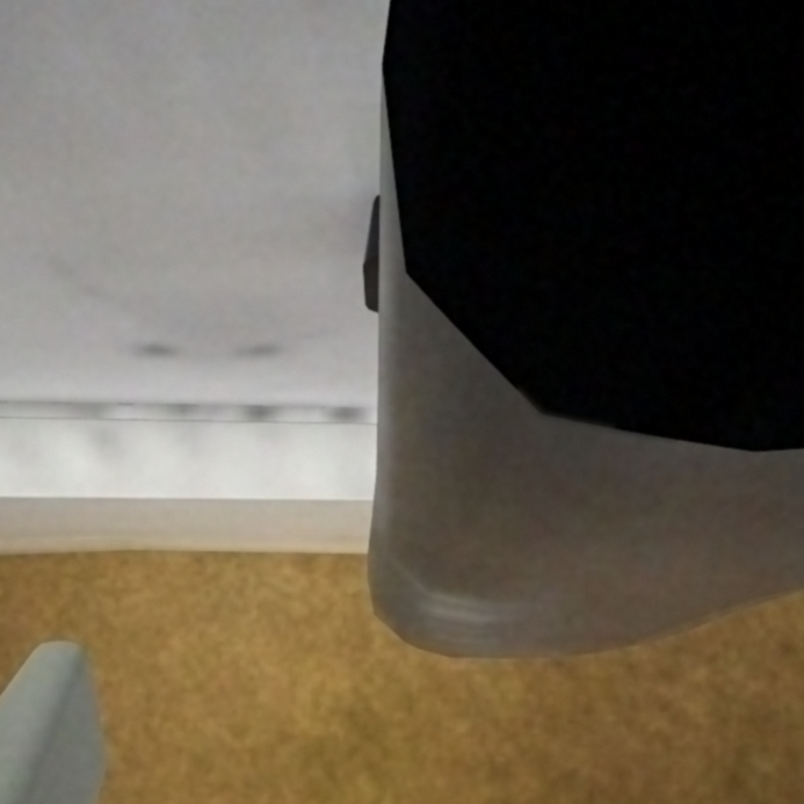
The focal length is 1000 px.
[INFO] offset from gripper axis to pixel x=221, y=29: left 26 mm, up 55 mm
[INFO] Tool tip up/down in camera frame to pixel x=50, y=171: up
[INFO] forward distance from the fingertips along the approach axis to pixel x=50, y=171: 60 mm
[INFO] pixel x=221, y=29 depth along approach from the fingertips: 38 mm
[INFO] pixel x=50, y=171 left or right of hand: left
